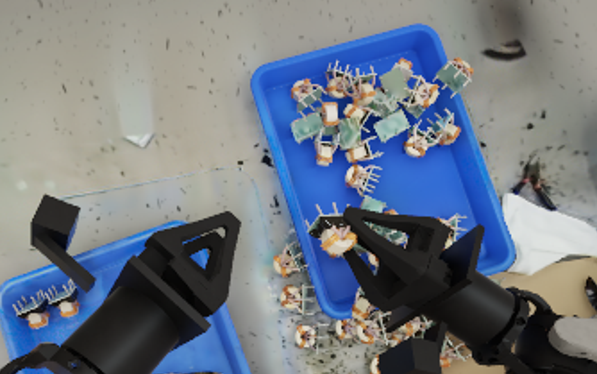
Please determine how far apart the spot at (4, 95) and the coil component at (333, 224) are. Answer in a sentence.
My estimate is 462 mm.
Could you estimate how far the white cloth at (554, 242) is from the camera? Tell me briefly.
589 mm, roughly.
Which of the spot at (383, 337) and the coil component at (333, 224) is at the greater distance from the camera? Answer in a sentence.
The spot at (383, 337) sits farther back.
Compare the spot at (587, 83) with the spot at (167, 45): which one is closer to the camera? Answer in a sentence.
The nearer one is the spot at (167, 45).
